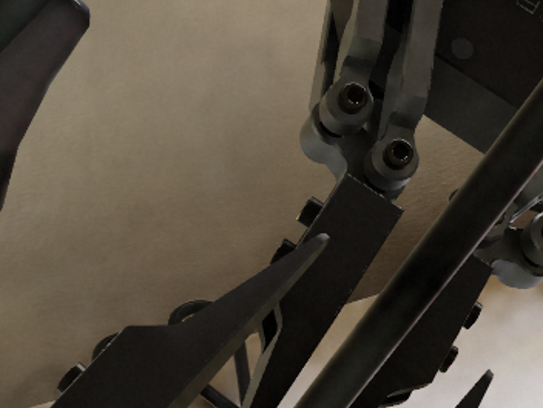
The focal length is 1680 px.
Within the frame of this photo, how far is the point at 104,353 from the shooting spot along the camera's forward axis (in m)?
0.24

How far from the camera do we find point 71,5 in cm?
24.9

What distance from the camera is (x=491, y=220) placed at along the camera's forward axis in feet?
0.80

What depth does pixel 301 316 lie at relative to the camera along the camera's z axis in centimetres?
29.7

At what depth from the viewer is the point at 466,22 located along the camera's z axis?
0.32 meters

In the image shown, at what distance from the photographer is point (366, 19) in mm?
308

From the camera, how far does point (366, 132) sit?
0.32 meters

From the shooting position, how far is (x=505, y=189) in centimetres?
23.8

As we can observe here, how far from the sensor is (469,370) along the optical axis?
32.97 inches
